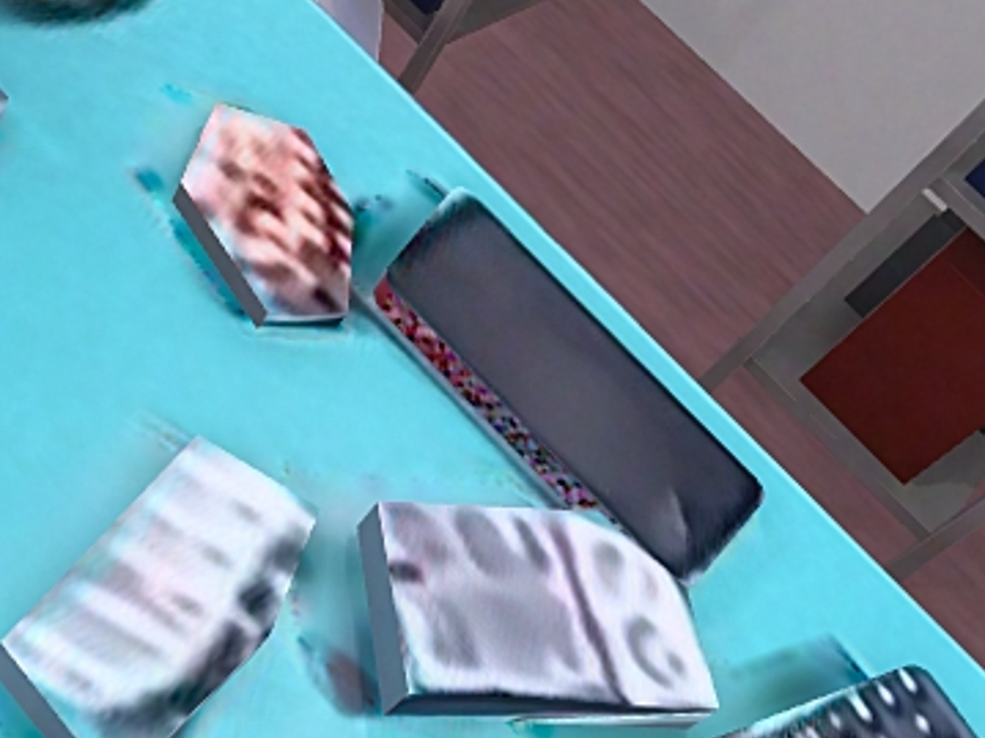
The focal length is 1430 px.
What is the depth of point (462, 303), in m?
0.529
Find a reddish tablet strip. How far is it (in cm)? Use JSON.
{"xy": [286, 251], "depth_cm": 50.8}
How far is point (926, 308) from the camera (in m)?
2.028
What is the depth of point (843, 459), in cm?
217.1
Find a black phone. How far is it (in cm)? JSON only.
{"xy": [670, 503], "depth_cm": 51.2}
